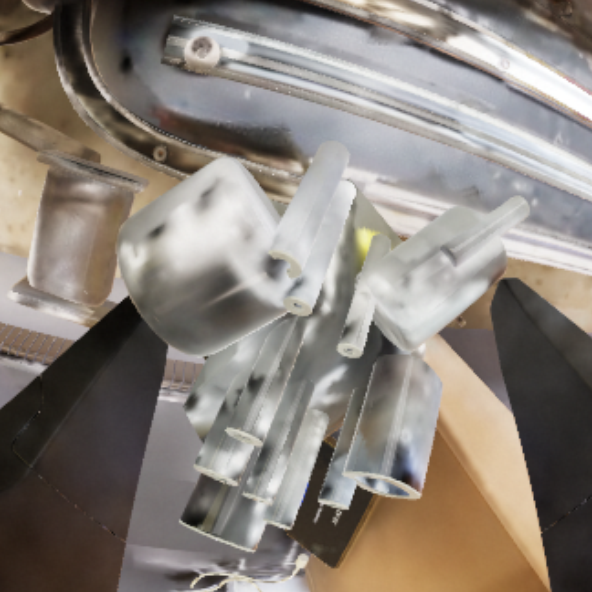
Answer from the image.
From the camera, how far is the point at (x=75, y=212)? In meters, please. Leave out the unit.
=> 0.130
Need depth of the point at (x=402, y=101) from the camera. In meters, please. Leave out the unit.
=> 0.165
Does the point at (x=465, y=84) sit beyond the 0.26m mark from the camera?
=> No
